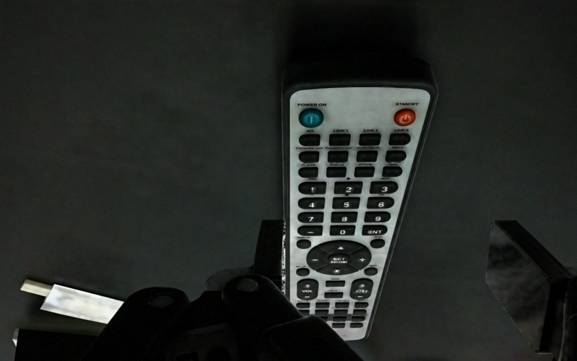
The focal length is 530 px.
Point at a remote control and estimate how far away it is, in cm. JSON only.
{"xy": [365, 138], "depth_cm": 18.0}
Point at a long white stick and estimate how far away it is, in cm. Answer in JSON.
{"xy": [66, 297], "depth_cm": 30.7}
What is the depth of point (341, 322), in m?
0.300
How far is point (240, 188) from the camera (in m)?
0.237
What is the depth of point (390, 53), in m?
0.179
